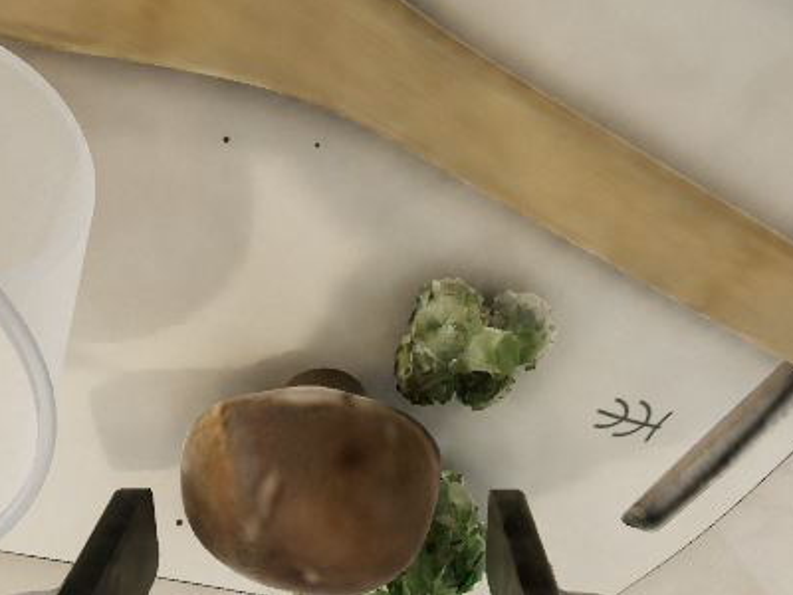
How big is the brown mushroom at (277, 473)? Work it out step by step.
Real size ≈ 5.6 cm
Edges: (180, 454), (435, 505)
Size in pixels = √((435 - 180)² + (505 - 454)²) = 260 px
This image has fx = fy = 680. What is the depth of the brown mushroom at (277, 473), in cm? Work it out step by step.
Distance = focal length × real size / size in pixels = 680 × 5.6 / 260 = 14.6 cm
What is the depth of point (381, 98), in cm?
12.5
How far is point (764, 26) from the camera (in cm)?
13.6
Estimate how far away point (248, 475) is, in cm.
13.3
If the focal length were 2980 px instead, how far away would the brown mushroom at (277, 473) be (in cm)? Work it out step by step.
Distance = focal length × real size / size in pixels = 2980 × 5.6 / 260 = 64.2 cm
